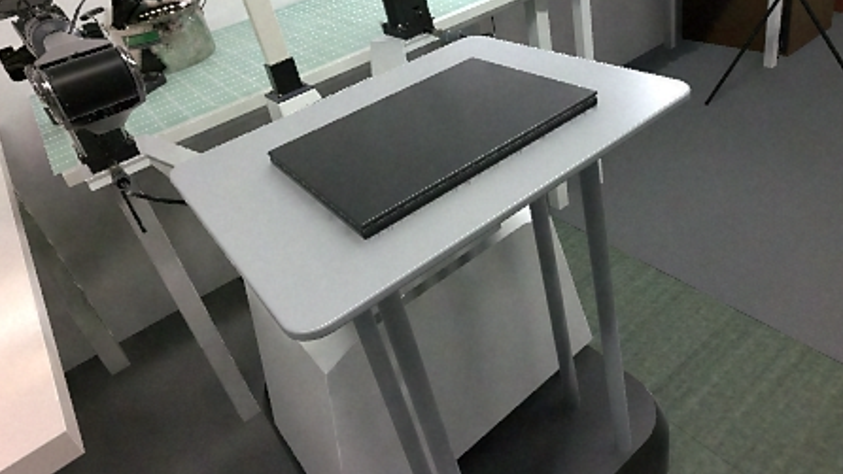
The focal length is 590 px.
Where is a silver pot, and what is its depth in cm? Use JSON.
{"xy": [152, 38], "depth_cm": 128.0}
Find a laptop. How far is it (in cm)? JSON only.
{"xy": [360, 167], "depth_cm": 62.0}
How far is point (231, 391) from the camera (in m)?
1.340
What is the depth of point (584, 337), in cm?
113.3
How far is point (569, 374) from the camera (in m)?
1.004
